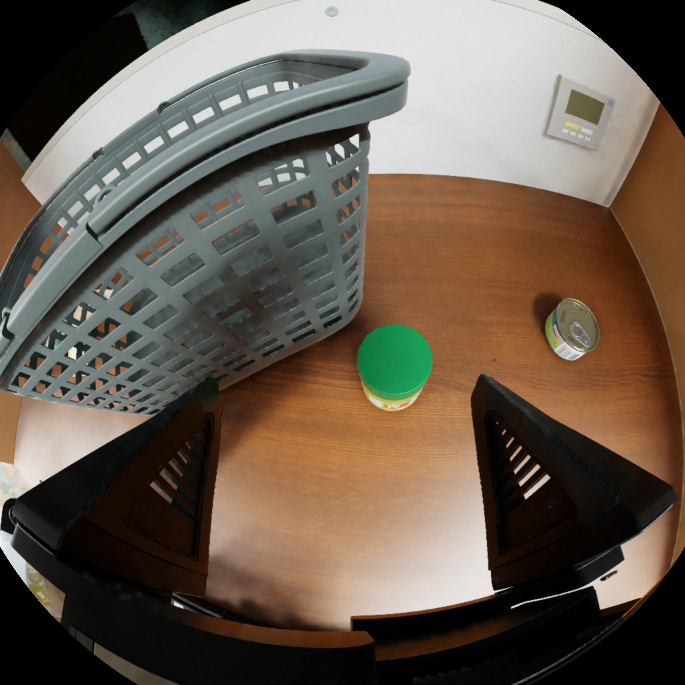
left or right from the gripper to the small tin can	Right.
closer to TCP (the surface at (550, 284)/the grey plastic basket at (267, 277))	The grey plastic basket.
gripper nearer the surface at (96, 296) vs the surface at (572, 373)	The surface at (96, 296).
